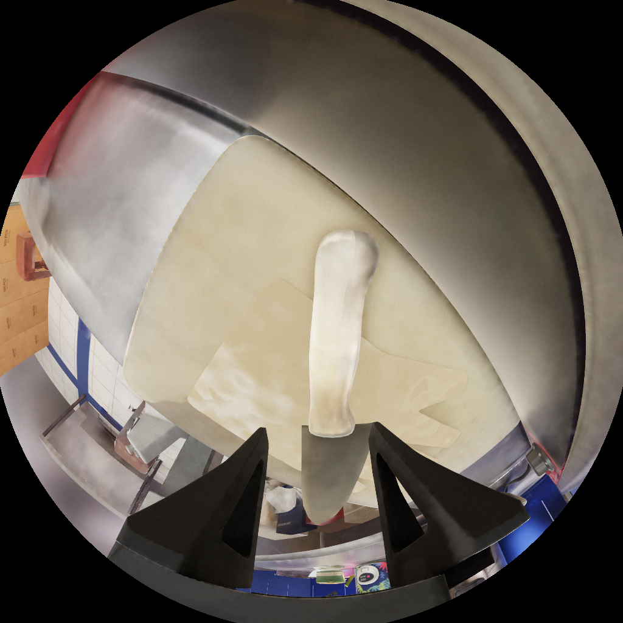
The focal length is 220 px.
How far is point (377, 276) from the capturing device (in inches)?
4.52

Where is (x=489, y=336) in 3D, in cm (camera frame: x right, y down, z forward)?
(9.2, 1.3, 8.8)

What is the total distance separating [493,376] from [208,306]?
0.735 ft

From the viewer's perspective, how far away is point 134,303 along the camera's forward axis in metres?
0.14

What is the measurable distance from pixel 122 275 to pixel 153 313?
53 mm

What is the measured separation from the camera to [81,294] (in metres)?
0.14

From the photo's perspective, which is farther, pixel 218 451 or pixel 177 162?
pixel 218 451

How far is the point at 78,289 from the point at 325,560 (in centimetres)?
103.0

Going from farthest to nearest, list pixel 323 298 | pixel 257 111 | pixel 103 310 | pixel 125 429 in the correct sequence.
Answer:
pixel 125 429 > pixel 103 310 > pixel 323 298 > pixel 257 111

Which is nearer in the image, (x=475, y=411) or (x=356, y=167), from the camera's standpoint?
(x=356, y=167)

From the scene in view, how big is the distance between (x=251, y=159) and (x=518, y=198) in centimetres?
11.7

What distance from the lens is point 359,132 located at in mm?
40

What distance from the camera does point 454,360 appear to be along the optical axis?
132mm

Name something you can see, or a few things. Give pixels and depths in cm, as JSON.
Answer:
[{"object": "large white handled knife", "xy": [337, 463], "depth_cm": 15.8}]

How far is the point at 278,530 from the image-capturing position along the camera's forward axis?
81.7cm

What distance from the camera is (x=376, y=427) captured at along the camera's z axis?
0.276ft

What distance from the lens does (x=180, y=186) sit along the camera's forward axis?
112 millimetres

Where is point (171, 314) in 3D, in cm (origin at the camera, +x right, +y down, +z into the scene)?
(-9.2, 0.2, 12.5)
